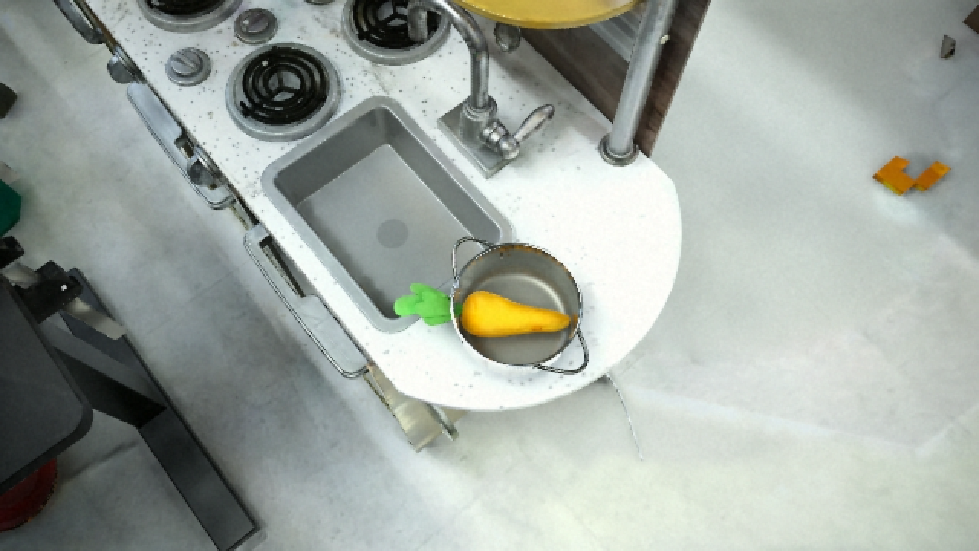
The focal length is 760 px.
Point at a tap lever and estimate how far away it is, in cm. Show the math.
Position in the image: (545, 115)
Opposite edges: (497, 151), (542, 105)
Size in the image = √((542 − 497)² + (151 − 105)²) = 64 px
True size ≈ 7.1 cm
Depth = focal length × true size ÷ size in the image = 760 × 7.1 ÷ 64 = 84.3 cm
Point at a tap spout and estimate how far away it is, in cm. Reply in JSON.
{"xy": [450, 13], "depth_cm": 70.7}
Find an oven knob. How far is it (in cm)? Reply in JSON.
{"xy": [207, 176], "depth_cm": 92.5}
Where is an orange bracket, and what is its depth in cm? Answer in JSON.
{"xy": [891, 169], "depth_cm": 149.6}
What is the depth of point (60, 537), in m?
1.252
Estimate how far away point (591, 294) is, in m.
0.809
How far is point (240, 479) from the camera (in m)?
1.288
